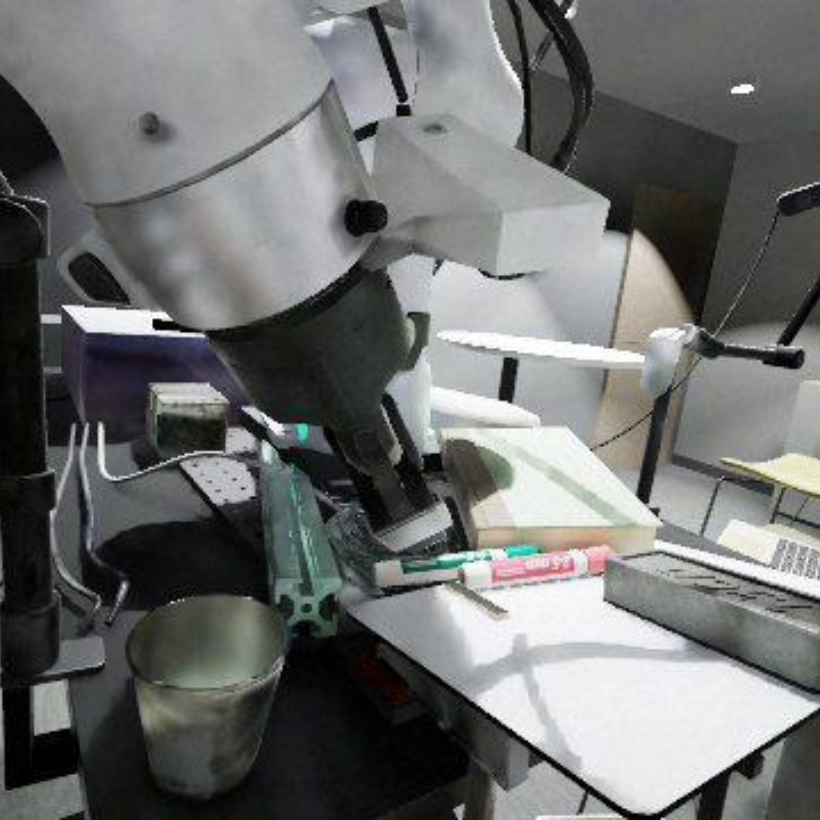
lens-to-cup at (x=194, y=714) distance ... 23 centimetres
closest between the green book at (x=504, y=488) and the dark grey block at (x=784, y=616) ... the dark grey block
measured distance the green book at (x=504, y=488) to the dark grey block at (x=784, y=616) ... 23 centimetres
